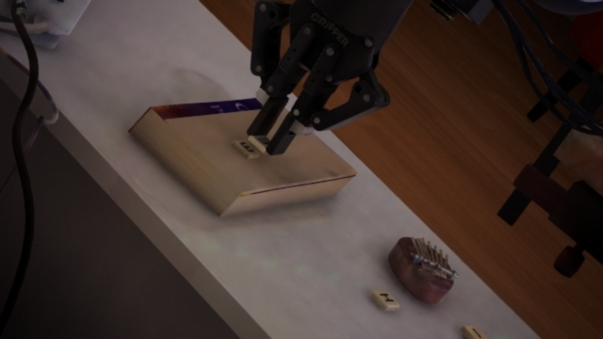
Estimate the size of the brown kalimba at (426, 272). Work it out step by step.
Real size ≈ 6.1 cm
Edge pixels: (393, 247), (449, 290)
Apparent size = √((449 − 393)² + (290 − 247)²) = 71 px
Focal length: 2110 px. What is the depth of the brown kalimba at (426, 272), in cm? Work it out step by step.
Distance = focal length × real size / apparent size = 2110 × 6.1 / 71 = 181.3 cm
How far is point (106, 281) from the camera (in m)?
1.601
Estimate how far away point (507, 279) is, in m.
3.621
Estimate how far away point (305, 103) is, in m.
1.636
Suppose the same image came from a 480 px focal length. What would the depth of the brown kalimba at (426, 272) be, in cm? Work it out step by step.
Distance = focal length × real size / apparent size = 480 × 6.1 / 71 = 41.2 cm
